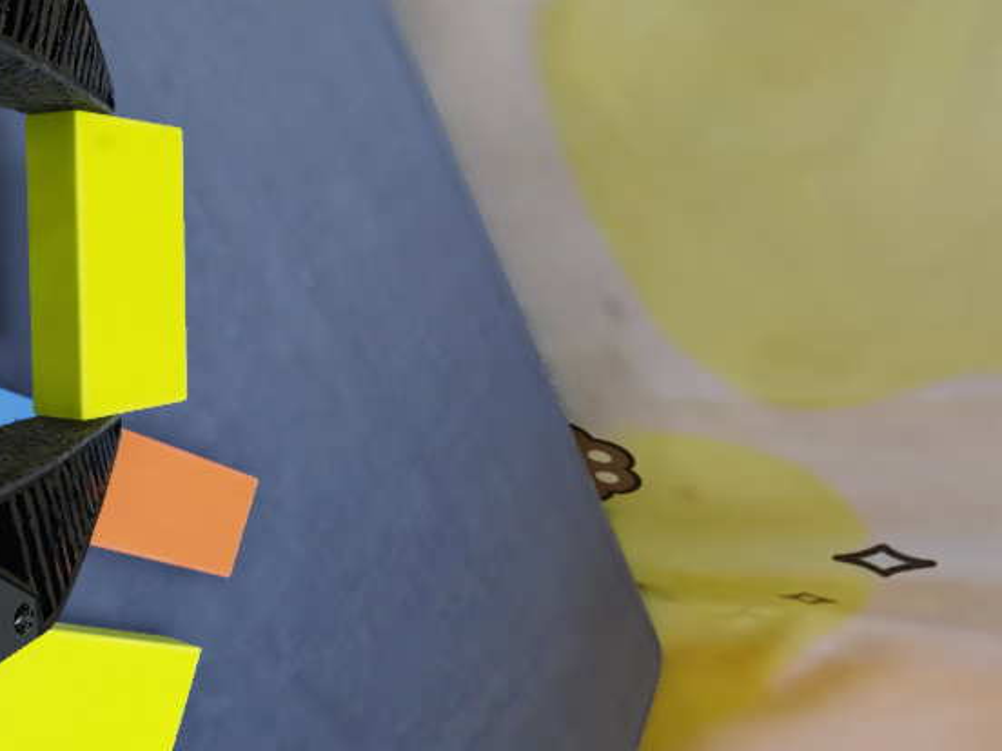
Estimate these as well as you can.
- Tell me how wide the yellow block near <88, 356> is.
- 31 mm
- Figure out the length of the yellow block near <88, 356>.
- 57 mm
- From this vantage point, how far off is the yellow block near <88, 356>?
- 176 mm
